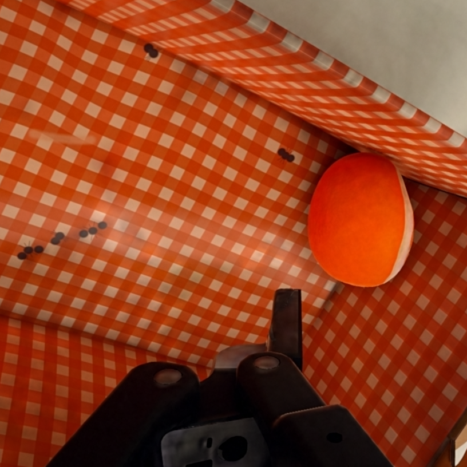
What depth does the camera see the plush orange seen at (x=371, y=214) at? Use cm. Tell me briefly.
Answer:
The plush orange seen at (x=371, y=214) sits 23.6 centimeters from the camera.
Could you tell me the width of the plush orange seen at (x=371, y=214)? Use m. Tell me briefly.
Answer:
In reality, the plush orange seen at (x=371, y=214) is 0.043 meters wide.
